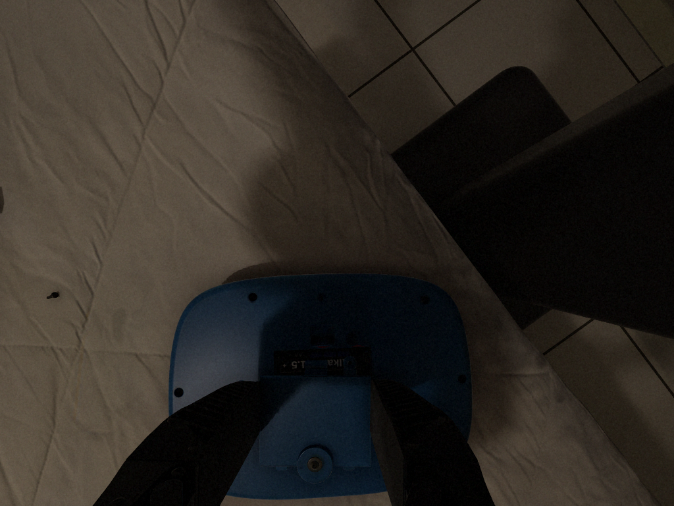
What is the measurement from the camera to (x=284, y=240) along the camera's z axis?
19.8 centimetres

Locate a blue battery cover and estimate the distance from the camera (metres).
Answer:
(291, 427), 0.142 metres

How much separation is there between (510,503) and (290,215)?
9.76 inches

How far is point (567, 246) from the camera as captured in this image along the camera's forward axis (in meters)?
0.24

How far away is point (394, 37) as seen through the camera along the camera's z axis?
33.00 inches

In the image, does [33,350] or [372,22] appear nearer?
[33,350]

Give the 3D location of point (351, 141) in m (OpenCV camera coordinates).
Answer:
(0.010, -0.080, 0.205)

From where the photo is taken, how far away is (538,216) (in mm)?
245

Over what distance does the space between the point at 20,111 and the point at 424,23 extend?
0.98 metres

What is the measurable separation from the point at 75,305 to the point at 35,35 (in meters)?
0.19

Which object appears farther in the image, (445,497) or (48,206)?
(48,206)

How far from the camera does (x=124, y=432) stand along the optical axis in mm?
193

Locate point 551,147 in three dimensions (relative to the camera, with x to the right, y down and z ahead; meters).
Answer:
(0.170, -0.083, 0.225)

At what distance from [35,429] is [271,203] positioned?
22.3 cm

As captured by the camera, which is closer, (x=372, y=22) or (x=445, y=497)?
(x=445, y=497)

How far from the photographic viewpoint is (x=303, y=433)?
0.14 m

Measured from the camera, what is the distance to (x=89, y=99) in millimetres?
198

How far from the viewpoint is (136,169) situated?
0.645 feet
